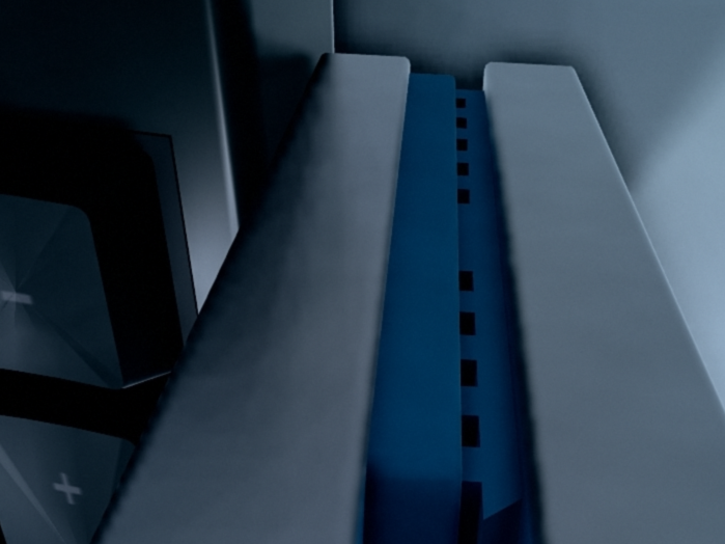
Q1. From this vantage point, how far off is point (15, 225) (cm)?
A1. 7.5 centimeters

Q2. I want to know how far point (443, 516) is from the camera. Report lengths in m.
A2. 0.039 meters

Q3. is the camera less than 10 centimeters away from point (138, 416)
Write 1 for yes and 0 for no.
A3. 1

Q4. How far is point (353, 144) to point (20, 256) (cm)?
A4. 2.5 centimeters

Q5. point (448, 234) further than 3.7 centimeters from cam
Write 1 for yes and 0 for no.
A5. 1

